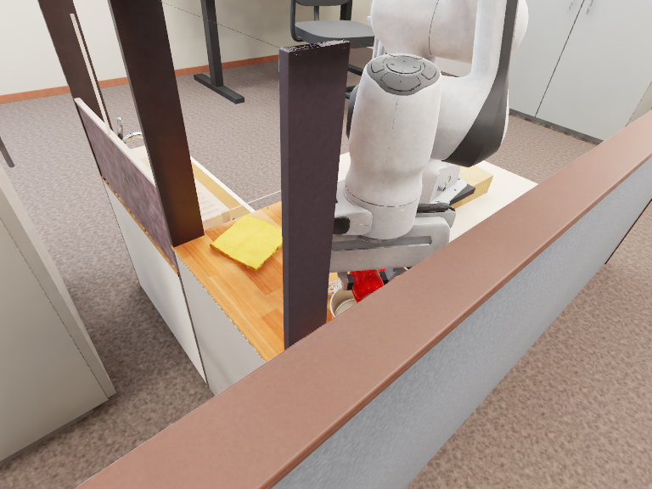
Operator: Tell me if the yellow towel @ (x=247, y=247) is beyond 35cm from the camera.
A: No B: Yes
Robot: B: Yes
Operator: Let me know the depth of pixel (x=96, y=407).
A: 150.1cm B: 94.2cm
Robot: B: 94.2cm
Operator: How long would a straight line from the yellow towel @ (x=247, y=247) to pixel (x=96, y=407) be?
A: 63.6cm B: 42.3cm
Robot: A: 63.6cm
Operator: Looking at this photo, what's the depth of pixel (x=127, y=233)?
A: 34.6cm B: 104.0cm C: 180.3cm D: 59.9cm
Robot: B: 104.0cm
Operator: How far away does pixel (x=504, y=417) sit from the point where this was shot?
A: 98.5cm B: 62.6cm
Robot: A: 98.5cm
Operator: Quick one: depth of pixel (x=576, y=328)?
A: 284.5cm B: 187.0cm C: 432.9cm D: 122.9cm
Robot: D: 122.9cm
Operator: I need the actual distance from pixel (x=504, y=417) to pixel (x=460, y=42), not the on-screen one.
A: 89.1cm B: 336.1cm C: 652.6cm D: 173.1cm
Robot: A: 89.1cm
